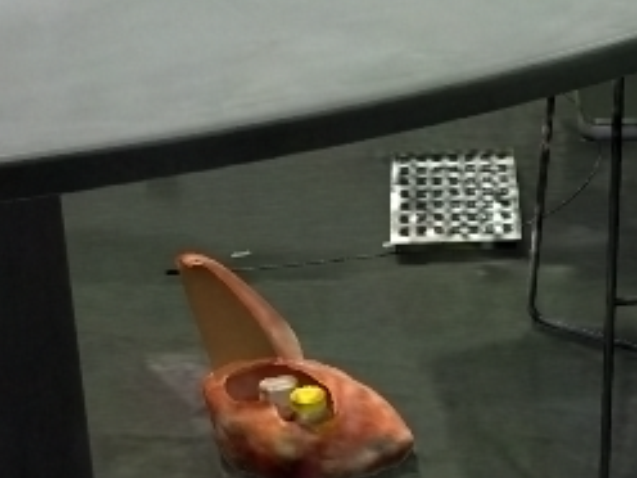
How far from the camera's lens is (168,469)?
2445 millimetres

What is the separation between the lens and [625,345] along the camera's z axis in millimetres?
2634

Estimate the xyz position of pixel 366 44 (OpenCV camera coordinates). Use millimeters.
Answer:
(12, -50, 537)

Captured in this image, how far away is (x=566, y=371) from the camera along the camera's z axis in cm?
259.9

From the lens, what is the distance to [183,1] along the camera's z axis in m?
0.583

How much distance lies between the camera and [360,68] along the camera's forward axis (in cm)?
52.0

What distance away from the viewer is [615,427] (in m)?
2.464

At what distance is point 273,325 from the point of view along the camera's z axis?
243.9cm

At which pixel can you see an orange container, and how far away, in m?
(381,440), 2.367 m

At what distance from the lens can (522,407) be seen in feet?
8.278

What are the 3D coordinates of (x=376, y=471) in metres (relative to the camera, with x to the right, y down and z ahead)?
(0.066, 0.264, 2.379)
